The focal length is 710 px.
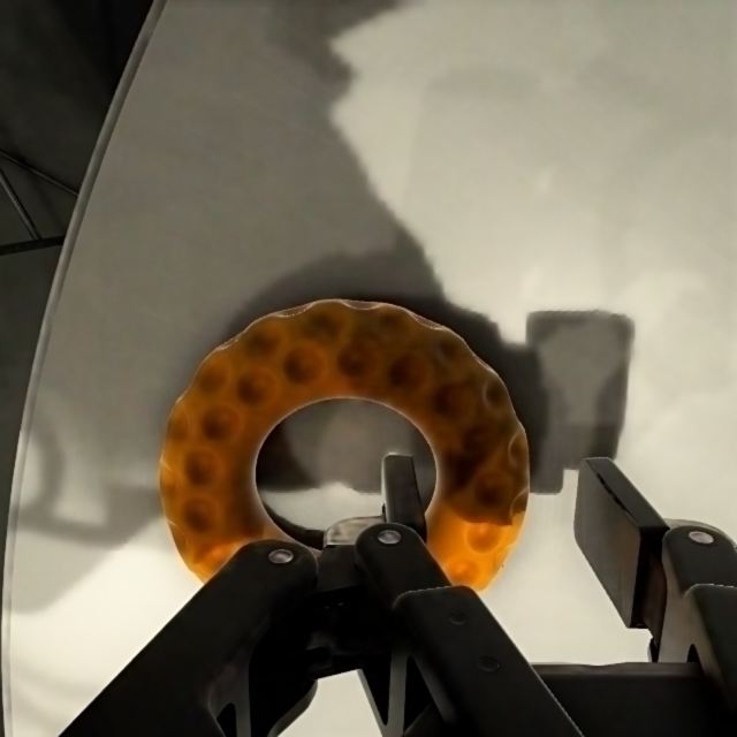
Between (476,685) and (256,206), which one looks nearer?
(476,685)

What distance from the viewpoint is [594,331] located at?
6.91 inches

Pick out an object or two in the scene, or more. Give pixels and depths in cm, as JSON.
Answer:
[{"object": "dimpled ring", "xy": [470, 401], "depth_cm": 15.7}]

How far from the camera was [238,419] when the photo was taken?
15.6 centimetres

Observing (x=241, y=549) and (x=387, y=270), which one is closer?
(x=241, y=549)

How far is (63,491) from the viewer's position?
0.605ft

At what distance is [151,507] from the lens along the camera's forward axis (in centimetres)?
18.6

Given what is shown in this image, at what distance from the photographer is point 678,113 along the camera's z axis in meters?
0.162

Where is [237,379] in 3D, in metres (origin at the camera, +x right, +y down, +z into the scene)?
(-0.028, 0.002, 0.154)

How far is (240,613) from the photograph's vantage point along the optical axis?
0.102 meters

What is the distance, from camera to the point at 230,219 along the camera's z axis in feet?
0.546

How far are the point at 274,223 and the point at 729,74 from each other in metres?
0.108

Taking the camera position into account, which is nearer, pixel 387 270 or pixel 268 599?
pixel 268 599

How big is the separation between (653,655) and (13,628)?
16.4 centimetres

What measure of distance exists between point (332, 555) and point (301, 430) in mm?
57

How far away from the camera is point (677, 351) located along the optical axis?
0.582 ft

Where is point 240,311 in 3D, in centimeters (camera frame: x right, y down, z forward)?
(-3.1, -1.4, 17.3)

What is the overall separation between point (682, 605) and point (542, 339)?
81mm
